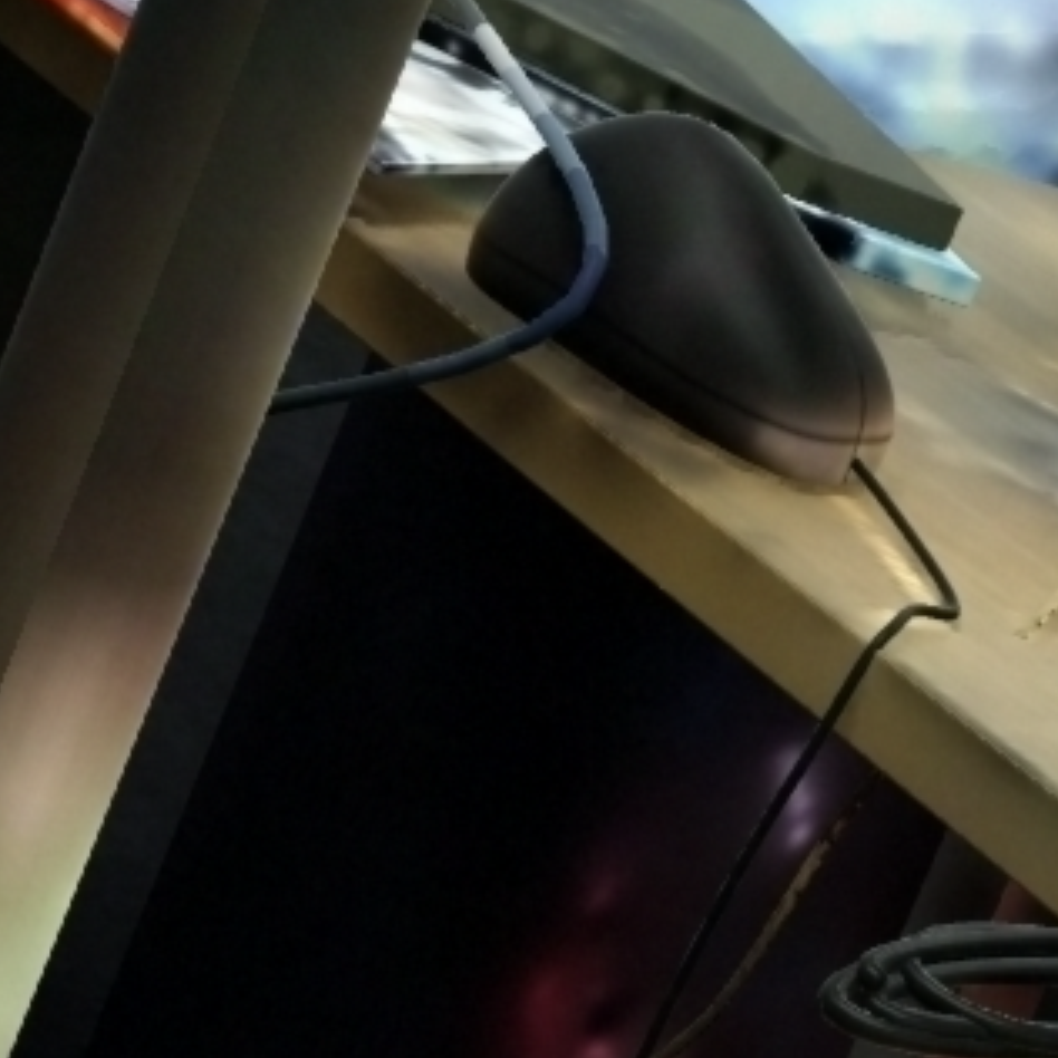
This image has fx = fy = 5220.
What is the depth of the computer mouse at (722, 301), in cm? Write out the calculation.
True size ≈ 6.9 cm
Opposite edges: (651, 408), (789, 201)
Size in the image = sqrt((789 - 651)^2 + (408 - 201)^2) = 249 px
Depth = focal length * true size / size in the image = 5220 * 6.9 / 249 = 144.7 cm
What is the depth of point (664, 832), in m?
2.720
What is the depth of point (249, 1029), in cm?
261.4
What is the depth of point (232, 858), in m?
2.548
